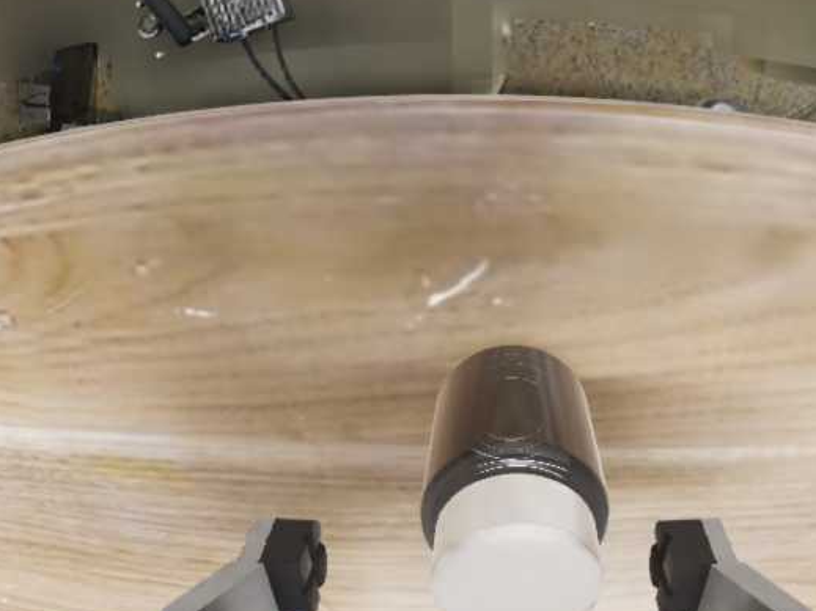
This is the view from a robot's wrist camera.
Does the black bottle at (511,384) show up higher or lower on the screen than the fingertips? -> higher
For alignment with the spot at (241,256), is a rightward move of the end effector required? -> no
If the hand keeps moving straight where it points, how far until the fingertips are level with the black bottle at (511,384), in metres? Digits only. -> 0.033
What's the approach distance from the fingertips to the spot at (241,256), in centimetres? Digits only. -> 6.3
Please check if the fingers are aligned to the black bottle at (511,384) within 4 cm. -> yes
